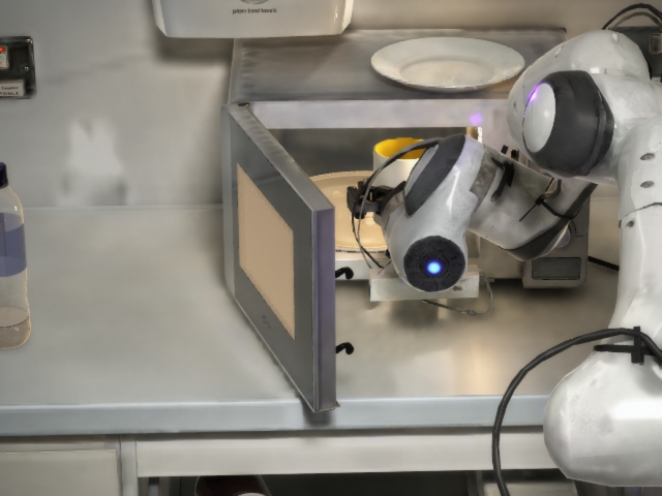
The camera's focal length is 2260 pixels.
From this vantage point, how far off is the plate at (x=476, y=61)? Answer in centimeters. Answer in JSON.

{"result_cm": 283}

From this vantage point, how far off is the spot at (x=32, y=319)? Answer in centimeters. Answer in JSON.

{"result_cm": 274}

From this vantage point, how far off is the spot at (x=624, y=288)? Answer in centimeters. Answer in JSON.

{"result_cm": 207}

From this vantage point, how far off is the spot at (x=404, y=239)? Answer in centimeters. Answer in JSON.

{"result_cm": 254}

From this vantage point, how far off is the spot at (x=216, y=150)? Answer in centimeters. Answer in JSON.

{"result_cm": 304}

From this vantage point, how far off is the spot at (x=630, y=58)? Answer in centimeters. Answer in JSON.

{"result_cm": 226}

What distance separates the spot at (x=175, y=261) from the camera? Answer in centimeters. Answer in JSON.

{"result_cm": 290}

What is the distance between the camera and the spot at (x=459, y=228)? Answer in centimeters. Answer in JSON.

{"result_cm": 253}

